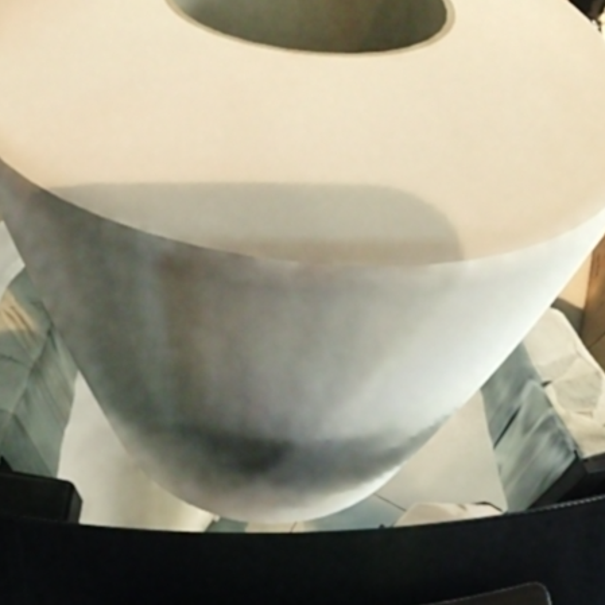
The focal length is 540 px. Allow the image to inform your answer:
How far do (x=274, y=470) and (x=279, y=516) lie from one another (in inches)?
1.54

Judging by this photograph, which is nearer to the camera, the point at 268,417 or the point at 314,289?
the point at 314,289

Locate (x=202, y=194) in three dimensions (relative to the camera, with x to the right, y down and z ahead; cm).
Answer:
(-0.7, -0.8, 3.8)

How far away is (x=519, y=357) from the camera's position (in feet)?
0.298

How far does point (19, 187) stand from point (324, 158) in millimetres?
25

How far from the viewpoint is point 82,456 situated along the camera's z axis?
0.995 feet

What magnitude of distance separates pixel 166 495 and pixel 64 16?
22.74 inches

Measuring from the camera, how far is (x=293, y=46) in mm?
87

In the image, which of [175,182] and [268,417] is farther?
[268,417]

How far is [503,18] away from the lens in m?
0.061

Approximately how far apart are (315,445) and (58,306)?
36 mm

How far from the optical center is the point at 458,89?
49mm

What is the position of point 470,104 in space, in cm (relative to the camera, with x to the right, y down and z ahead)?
(1.7, -1.9, 4.8)

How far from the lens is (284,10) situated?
0.080 meters

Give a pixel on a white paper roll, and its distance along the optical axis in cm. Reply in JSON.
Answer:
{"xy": [217, 205], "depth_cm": 3.7}

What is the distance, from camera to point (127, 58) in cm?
4.7

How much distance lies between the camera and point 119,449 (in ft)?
1.166
